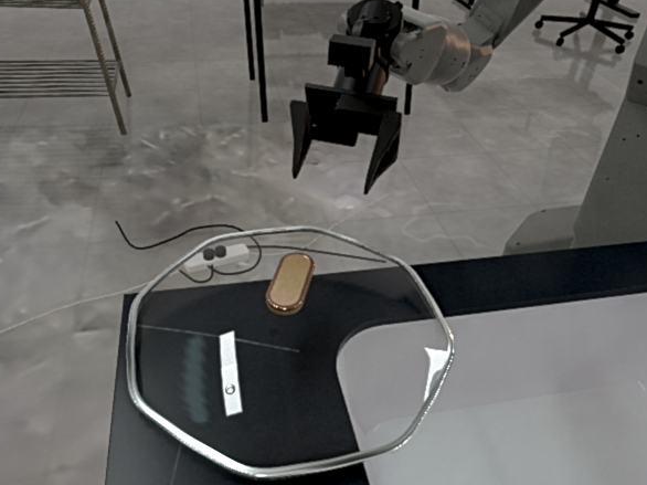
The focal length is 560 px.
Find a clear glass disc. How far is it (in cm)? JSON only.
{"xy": [360, 338], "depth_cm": 50.6}
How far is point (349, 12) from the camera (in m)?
0.66
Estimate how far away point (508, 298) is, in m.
0.61
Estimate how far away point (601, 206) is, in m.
1.00
